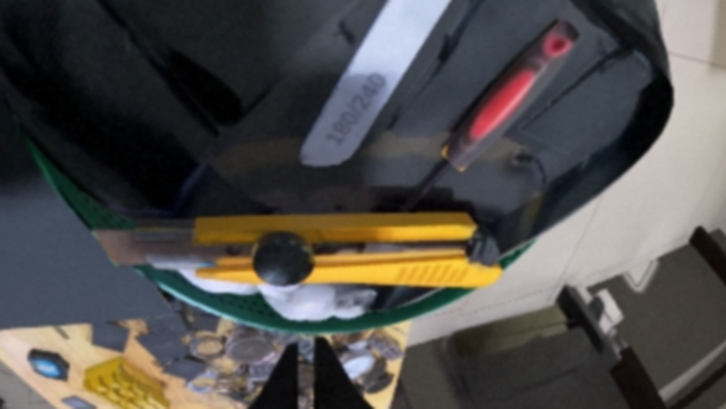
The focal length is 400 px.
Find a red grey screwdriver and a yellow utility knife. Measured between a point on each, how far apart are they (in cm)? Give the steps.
Red grey screwdriver: at (492, 125), depth ~ 15.1 cm
Yellow utility knife: at (405, 256), depth ~ 17.6 cm
Difference across the image ~ 6.5 cm
Depth difference = 17.6 - 15.1 = 2.5 cm
Distance = sqrt(difference across the image**2 + depth difference**2) = sqrt(6.5**2 + 2.5**2) = 7.0 cm
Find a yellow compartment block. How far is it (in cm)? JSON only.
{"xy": [138, 388], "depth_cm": 31.5}
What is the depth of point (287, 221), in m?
0.159
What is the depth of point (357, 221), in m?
0.162
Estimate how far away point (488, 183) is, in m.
0.189
